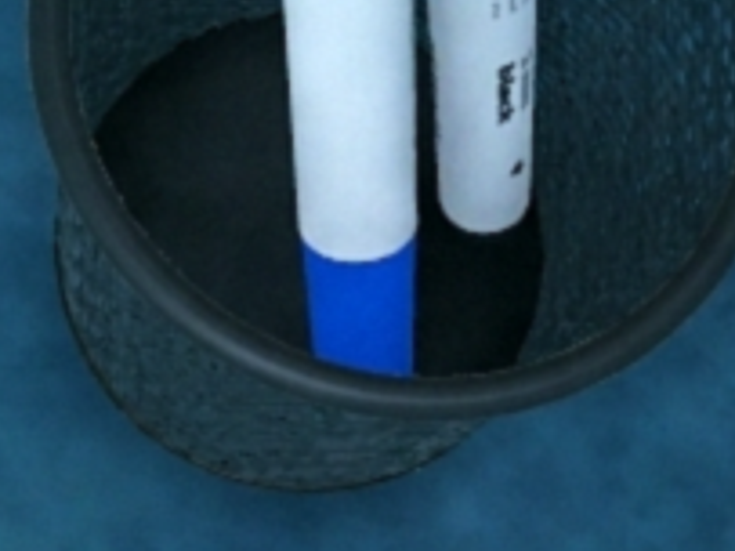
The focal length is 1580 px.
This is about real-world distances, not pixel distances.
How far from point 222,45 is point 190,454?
0.070m

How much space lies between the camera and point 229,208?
0.264 metres

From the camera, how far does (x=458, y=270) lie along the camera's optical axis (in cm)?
26.9

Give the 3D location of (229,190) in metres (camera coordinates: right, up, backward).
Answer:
(-0.023, 0.014, -0.265)

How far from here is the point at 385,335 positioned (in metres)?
0.230

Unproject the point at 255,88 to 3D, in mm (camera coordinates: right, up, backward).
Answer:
(-19, 32, -270)

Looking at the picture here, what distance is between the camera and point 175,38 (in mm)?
266

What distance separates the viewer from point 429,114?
0.901 feet

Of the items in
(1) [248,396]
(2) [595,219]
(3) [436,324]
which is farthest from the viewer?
(3) [436,324]

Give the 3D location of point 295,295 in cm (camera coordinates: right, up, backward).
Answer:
(-1.2, -0.3, -26.2)

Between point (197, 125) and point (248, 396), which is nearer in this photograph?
point (248, 396)

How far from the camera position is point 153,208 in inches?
10.31

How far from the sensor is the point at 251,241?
0.263 m

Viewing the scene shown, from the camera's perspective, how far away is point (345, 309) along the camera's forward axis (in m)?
0.226

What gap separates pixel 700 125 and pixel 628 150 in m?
0.030

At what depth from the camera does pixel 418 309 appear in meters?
0.266

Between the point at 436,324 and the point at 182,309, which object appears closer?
the point at 182,309

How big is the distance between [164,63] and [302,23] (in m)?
0.077

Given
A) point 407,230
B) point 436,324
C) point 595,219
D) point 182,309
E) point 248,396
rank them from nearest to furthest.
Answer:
point 182,309
point 248,396
point 407,230
point 595,219
point 436,324

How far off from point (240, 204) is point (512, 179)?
4.7cm

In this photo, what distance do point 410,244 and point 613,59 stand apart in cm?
4.1

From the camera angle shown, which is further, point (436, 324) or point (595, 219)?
point (436, 324)
